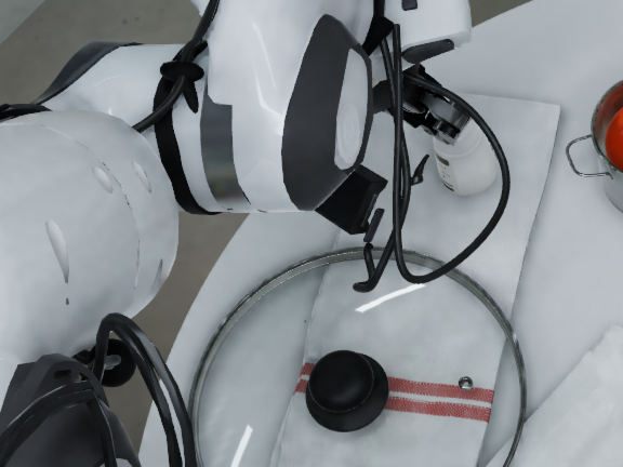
Operator: Measure the white salt shaker at pixel (464,169) to pixel (202,68), straight line.
(1) 0.4 metres (2) 0.8 metres (3) 1.5 metres (4) 0.2 metres
Robot: (1)
Operator: Measure pixel (594,92) to pixel (1,306), straight line.
(1) 0.8 metres (2) 0.4 metres (3) 0.2 metres
Robot: (1)
Operator: Measure pixel (527,272) to pixel (193,230), straight line.
(1) 1.8 metres (2) 1.0 metres
Robot: (2)
Operator: Measure pixel (81,419) to pixel (466,149), straight line.
(1) 1.1 metres (2) 1.8 metres (3) 0.7 metres
Robot: (3)
Operator: is pixel (193,230) nearer to camera compared to pixel (466,149)
(1) Yes (2) No
Robot: (2)
Operator: does the white salt shaker at pixel (464,169) sit further than 3.4 metres away from the lens
(1) No (2) Yes
Robot: (1)
Operator: Estimate depth: pixel (594,92).
(1) 0.8 metres (2) 1.6 metres (3) 0.4 metres (4) 3.1 metres
Robot: (2)
